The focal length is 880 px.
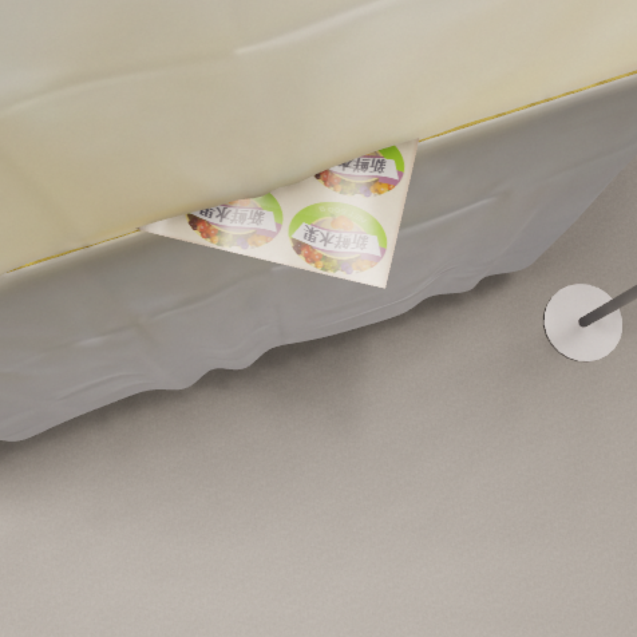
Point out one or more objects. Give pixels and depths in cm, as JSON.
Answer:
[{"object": "fruit sticker sheet", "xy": [285, 230], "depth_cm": 59.3}]

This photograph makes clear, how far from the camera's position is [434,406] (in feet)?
4.317

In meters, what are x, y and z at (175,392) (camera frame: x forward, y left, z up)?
(1.311, 0.212, -0.110)

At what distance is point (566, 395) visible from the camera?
1.323 meters

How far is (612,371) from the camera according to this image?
4.369 ft

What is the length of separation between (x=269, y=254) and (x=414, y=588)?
818 millimetres

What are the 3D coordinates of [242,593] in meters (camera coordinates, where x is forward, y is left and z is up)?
(1.261, 0.107, -0.389)

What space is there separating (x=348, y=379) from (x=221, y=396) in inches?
7.52

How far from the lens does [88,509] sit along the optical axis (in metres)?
1.278

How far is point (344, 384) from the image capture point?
1.319 metres

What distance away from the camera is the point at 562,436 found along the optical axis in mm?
1312

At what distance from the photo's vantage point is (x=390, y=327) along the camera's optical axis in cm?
133.6

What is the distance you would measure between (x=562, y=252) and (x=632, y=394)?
0.238 m

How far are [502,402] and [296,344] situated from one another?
320 millimetres

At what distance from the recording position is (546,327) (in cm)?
133.4

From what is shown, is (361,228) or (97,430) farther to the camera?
(97,430)

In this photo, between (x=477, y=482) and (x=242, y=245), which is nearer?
(x=242, y=245)
